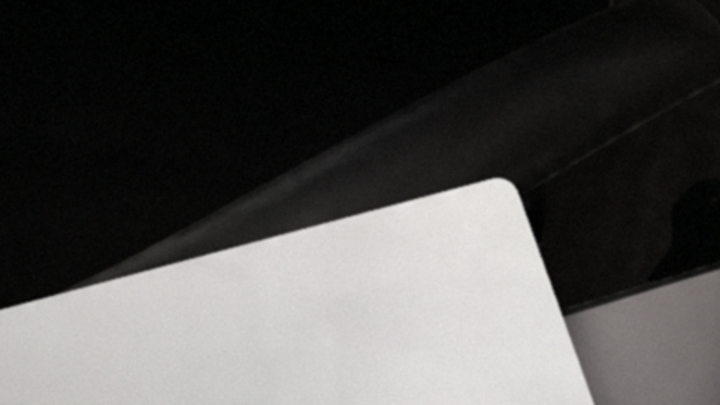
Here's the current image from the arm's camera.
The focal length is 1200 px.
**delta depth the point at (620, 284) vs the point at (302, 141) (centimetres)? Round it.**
approx. 48 centimetres

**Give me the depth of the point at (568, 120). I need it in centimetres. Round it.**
approx. 35 centimetres

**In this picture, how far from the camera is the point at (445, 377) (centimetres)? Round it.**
approx. 17 centimetres

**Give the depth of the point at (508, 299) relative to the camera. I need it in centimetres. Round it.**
approx. 18 centimetres

